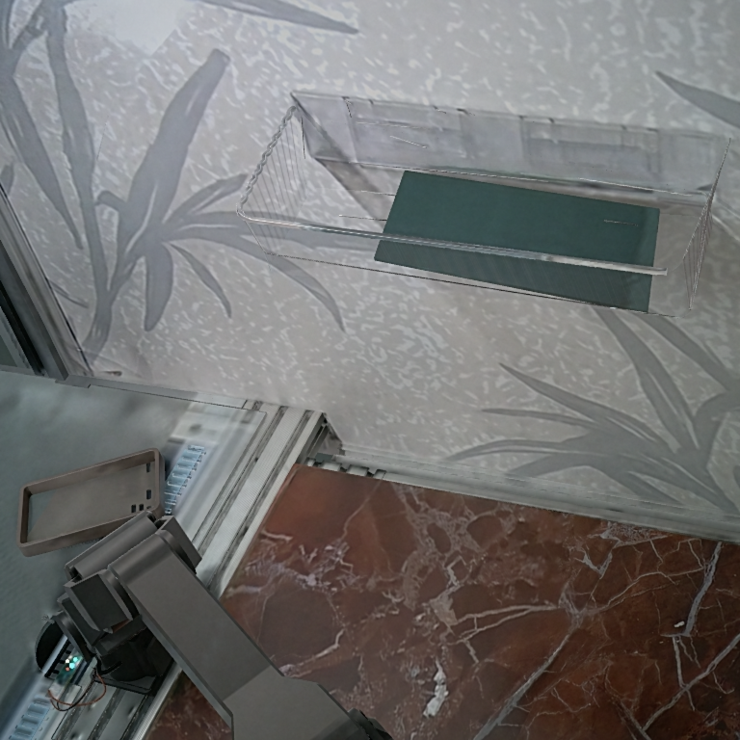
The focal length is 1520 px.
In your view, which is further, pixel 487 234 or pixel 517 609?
pixel 517 609

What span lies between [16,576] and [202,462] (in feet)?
0.70

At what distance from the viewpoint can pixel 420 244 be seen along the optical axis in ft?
3.69

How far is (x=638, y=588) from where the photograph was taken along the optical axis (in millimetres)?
1315

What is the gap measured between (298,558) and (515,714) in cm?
27.5

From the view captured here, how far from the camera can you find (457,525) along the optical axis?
140.9cm

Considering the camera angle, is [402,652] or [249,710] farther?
[402,652]

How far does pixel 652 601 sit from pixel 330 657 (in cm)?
28.5

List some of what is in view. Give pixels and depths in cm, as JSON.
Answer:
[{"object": "brown rectangular tray", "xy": [82, 512], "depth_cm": 152.1}, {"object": "clear basket", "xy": [343, 240], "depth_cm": 116.1}]

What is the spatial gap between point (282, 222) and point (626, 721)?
1.597 feet

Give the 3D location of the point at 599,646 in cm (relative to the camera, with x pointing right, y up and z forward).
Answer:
(19.4, -23.3, 128.2)

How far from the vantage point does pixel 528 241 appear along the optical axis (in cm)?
116.3

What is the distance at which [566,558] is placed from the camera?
1.35 meters

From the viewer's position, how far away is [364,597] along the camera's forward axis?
1373 mm

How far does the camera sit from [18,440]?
5.316ft

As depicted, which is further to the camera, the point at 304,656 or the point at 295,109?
the point at 304,656

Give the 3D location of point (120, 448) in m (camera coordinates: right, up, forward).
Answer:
(-0.259, -0.082, 1.577)

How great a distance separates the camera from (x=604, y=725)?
1.23m
